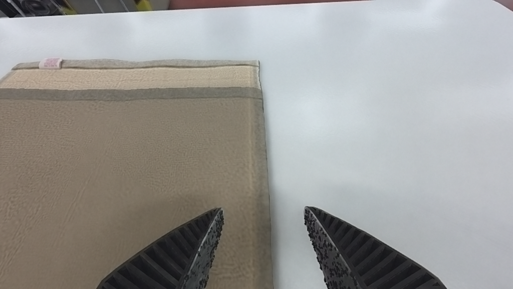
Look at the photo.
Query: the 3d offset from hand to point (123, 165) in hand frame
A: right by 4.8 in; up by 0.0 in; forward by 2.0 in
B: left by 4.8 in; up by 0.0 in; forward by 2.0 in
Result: B: left by 4.8 in; up by 0.0 in; forward by 2.0 in
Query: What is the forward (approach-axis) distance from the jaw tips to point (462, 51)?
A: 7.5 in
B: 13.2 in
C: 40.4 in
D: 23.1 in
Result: A: 7.5 in
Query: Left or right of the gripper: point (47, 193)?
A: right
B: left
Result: B: left
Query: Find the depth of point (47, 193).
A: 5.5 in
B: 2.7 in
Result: A: 5.5 in
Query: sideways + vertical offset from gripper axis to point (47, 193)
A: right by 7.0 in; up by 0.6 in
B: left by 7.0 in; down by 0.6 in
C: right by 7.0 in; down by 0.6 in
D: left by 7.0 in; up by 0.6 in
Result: B: left by 7.0 in; down by 0.6 in
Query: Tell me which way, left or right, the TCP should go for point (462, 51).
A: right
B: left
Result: A: right
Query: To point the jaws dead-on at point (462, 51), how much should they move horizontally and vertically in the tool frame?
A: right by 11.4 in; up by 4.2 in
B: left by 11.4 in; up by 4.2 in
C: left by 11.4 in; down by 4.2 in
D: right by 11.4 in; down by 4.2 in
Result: A: right by 11.4 in; up by 4.2 in
